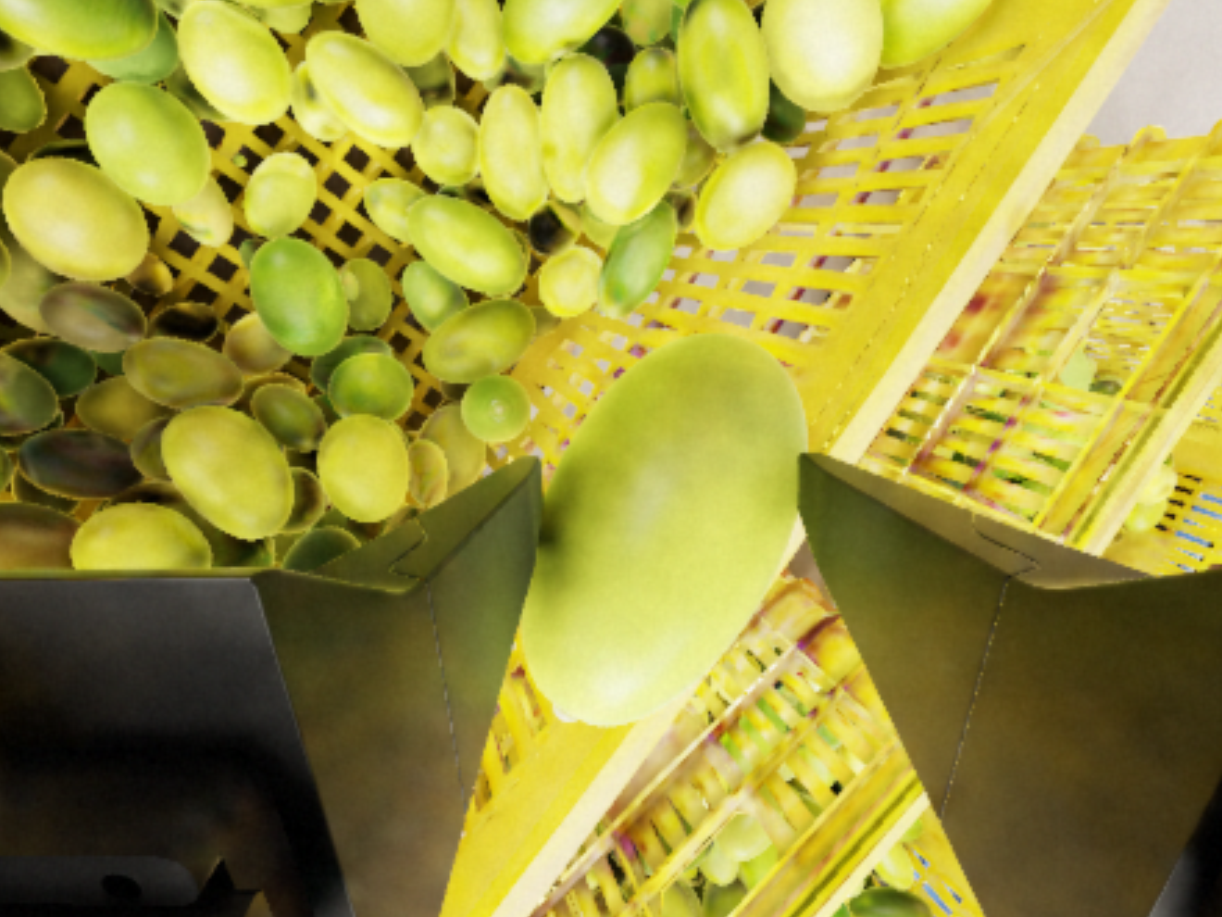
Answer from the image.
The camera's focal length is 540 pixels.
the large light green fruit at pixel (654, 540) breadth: 4.6 centimeters
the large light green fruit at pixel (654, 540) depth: 9.1 centimeters
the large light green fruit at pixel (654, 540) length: 8.1 centimeters
